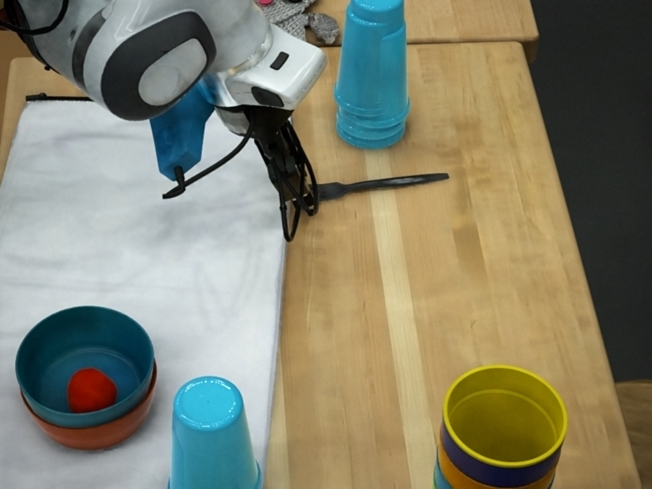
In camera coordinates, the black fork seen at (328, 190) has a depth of 1.4 metres.
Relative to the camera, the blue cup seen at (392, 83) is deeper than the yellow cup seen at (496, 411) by 0.4 metres.
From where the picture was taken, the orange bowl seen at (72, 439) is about 1.2 metres away.
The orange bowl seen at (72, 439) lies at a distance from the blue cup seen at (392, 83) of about 0.5 metres.
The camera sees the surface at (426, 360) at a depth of 1.3 metres.
